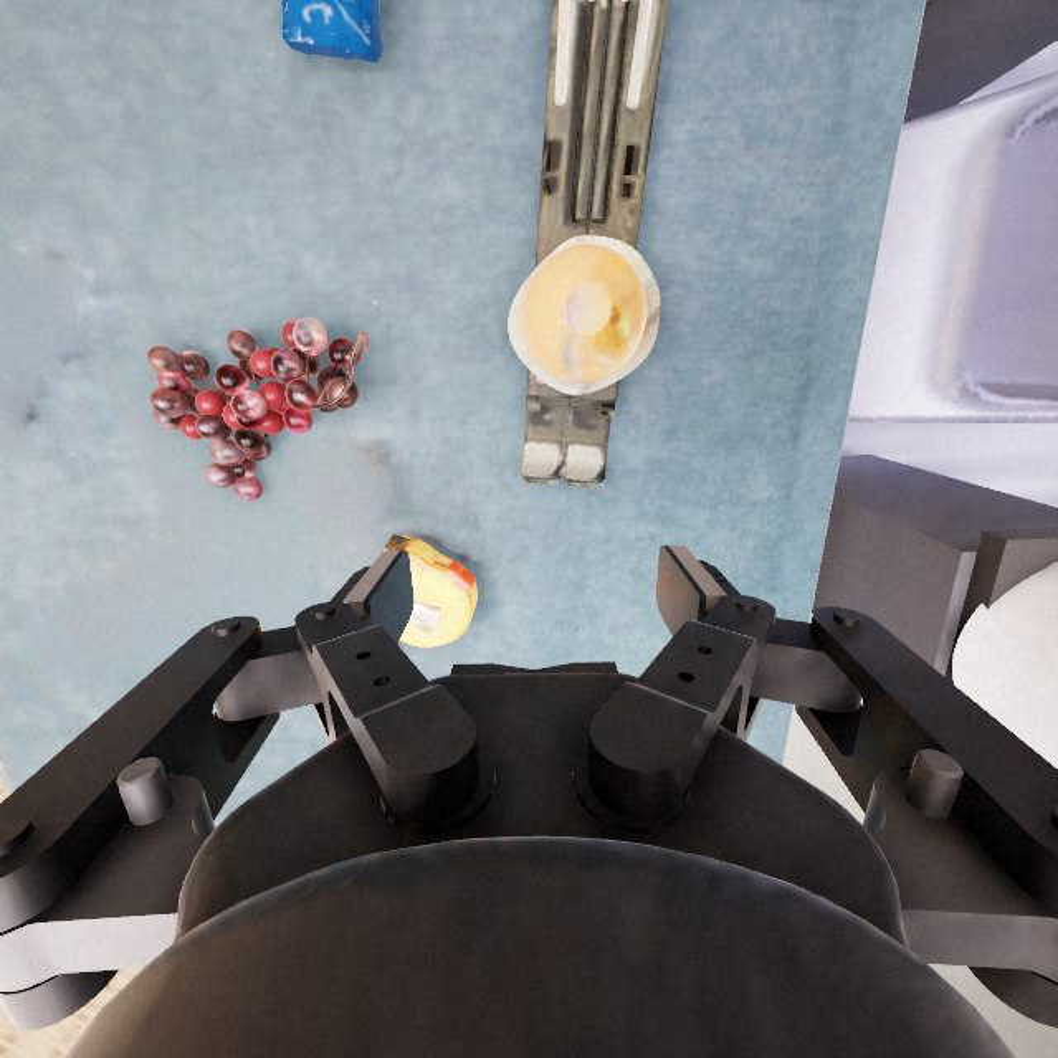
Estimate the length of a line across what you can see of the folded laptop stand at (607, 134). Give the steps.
Real size ≈ 5.6 cm
Endpoints: (544, 130), (651, 138)
Size in the image = √((651 - 544)² + (138 - 130)²) = 107 px
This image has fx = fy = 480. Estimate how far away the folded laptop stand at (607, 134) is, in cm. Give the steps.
Depth = focal length · real size / size in the image = 480 · 5.6 / 107 = 25.1 cm
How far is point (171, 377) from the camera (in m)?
0.29
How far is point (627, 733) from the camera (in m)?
0.06
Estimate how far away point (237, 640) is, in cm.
9.7
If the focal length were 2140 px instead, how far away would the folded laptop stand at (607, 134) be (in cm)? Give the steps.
Depth = focal length · real size / size in the image = 2140 · 5.6 / 107 = 112.0 cm
